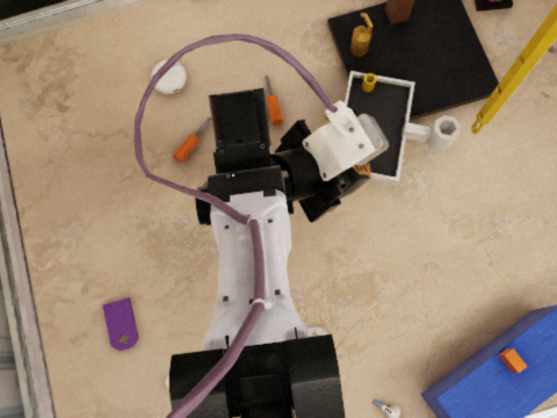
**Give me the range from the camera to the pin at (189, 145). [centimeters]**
Approximately 76.1 cm.

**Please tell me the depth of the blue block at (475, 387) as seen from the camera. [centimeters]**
Around 60.3 cm.

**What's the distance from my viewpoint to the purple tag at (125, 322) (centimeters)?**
About 71.2 cm.

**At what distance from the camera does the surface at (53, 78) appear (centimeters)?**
It's roughly 81.4 cm from the lens.

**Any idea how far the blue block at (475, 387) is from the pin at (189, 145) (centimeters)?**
About 46.0 cm, straight-line.

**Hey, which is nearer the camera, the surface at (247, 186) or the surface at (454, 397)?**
The surface at (247, 186), it seems.

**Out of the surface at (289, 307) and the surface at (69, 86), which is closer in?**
The surface at (289, 307), it seems.

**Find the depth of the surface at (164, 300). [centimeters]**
The surface at (164, 300) sits about 72.3 cm away.

